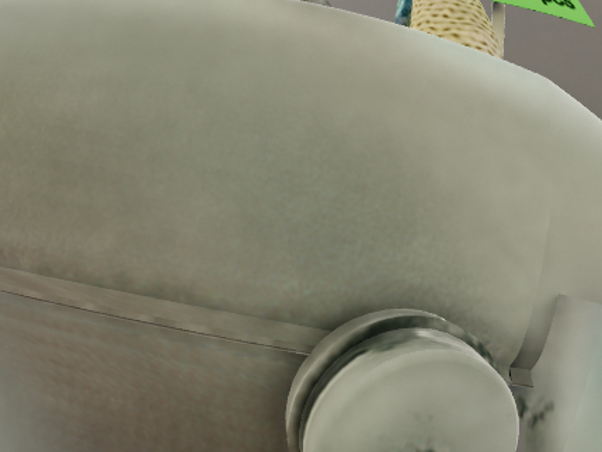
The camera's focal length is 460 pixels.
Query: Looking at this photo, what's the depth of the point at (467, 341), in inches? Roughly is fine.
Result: 4
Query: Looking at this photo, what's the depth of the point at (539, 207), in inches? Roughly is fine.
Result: 4
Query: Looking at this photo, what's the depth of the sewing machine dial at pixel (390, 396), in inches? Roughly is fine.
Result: 3
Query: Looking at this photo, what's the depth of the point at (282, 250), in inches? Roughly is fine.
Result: 4
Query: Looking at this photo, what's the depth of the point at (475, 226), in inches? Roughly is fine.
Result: 4
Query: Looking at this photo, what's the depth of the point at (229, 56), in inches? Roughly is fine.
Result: 4
